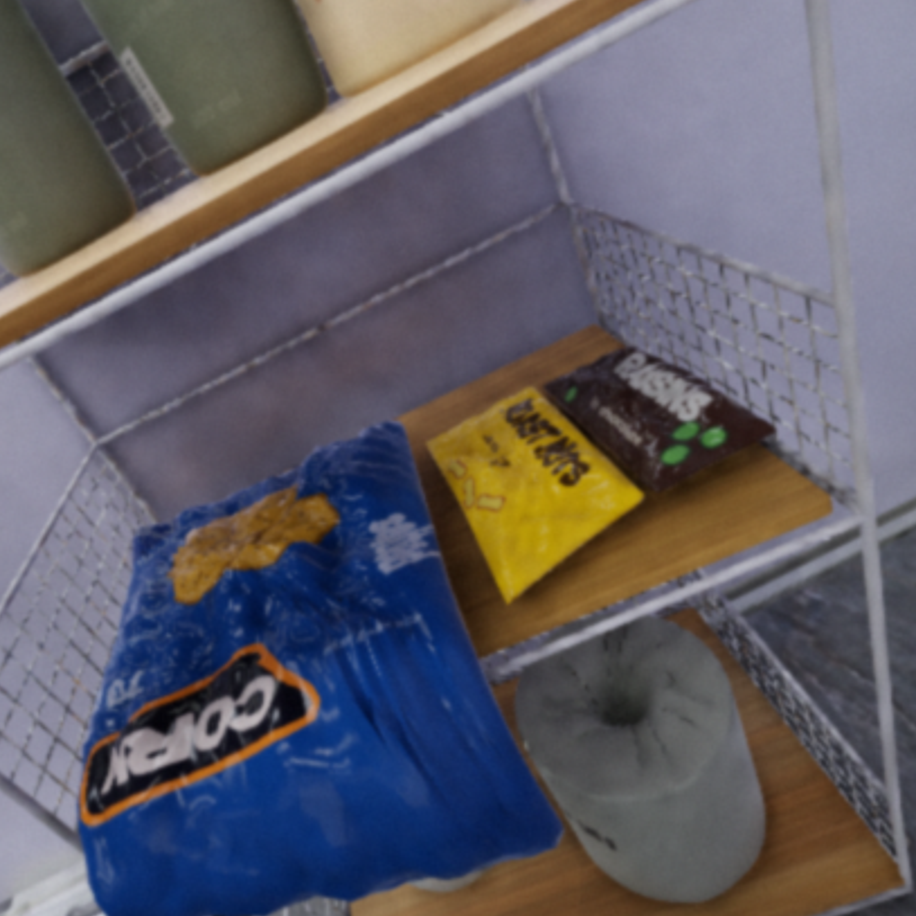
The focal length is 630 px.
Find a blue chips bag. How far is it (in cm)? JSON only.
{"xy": [343, 730], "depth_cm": 18.2}
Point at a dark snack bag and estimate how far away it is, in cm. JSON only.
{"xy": [660, 412], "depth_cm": 24.7}
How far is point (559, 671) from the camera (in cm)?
34.0
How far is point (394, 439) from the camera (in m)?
0.298
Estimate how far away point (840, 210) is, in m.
0.150
